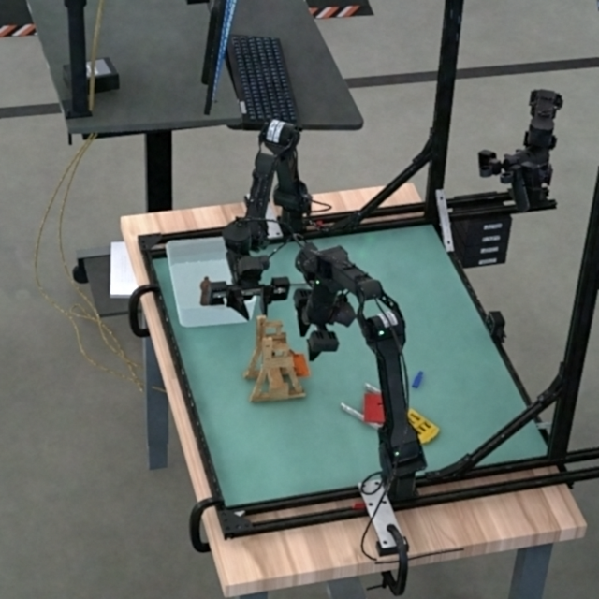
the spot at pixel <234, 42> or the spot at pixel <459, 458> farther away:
the spot at pixel <234, 42>
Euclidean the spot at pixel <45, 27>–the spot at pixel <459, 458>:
1.82 metres
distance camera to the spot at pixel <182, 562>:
4.50 metres
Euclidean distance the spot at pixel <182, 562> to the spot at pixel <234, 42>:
1.43 metres
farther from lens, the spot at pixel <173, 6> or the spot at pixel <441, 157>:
the spot at pixel <173, 6>
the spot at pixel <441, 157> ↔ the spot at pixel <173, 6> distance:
1.06 metres
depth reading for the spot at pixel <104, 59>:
4.45 metres
